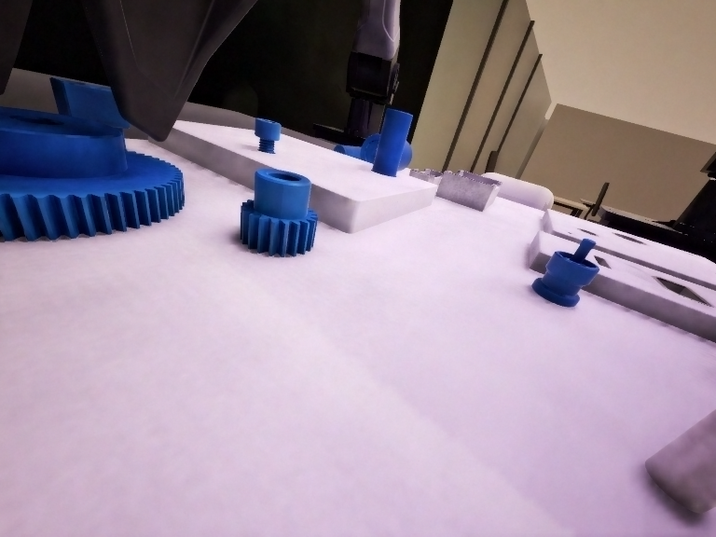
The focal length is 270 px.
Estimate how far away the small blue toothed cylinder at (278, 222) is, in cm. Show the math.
True size ≈ 2.5 cm
Endpoints: (278, 253), (280, 169)
Size in the image = √((280 - 278)² + (253 - 169)²) = 84 px
Distance from the camera = focal length · true size / size in the image = 270 · 2.5 / 84 = 8.0 cm
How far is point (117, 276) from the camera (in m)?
0.056
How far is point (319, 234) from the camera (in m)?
0.100
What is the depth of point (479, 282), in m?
0.095
